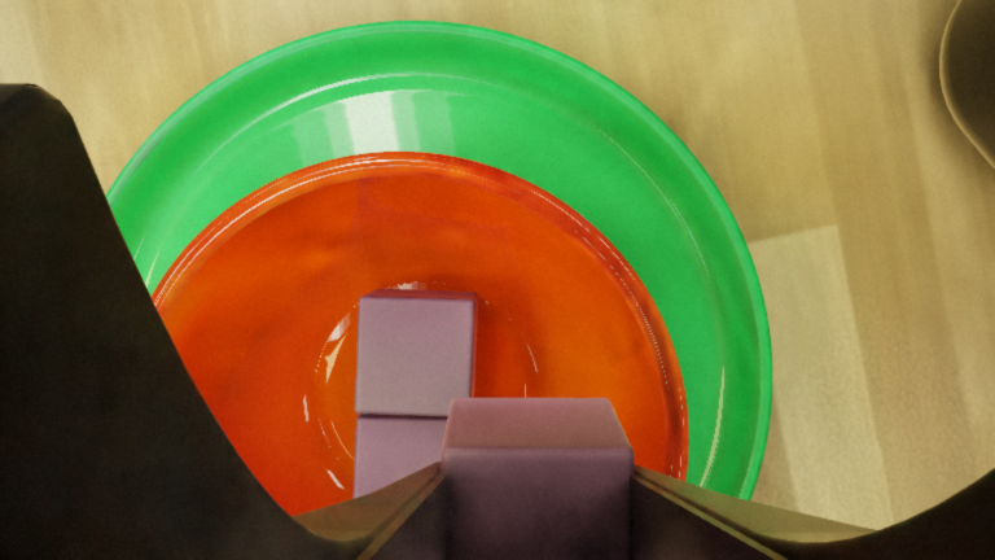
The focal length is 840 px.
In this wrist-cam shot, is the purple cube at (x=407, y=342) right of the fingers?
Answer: no
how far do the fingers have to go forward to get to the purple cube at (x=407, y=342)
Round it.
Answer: Close to 5cm.
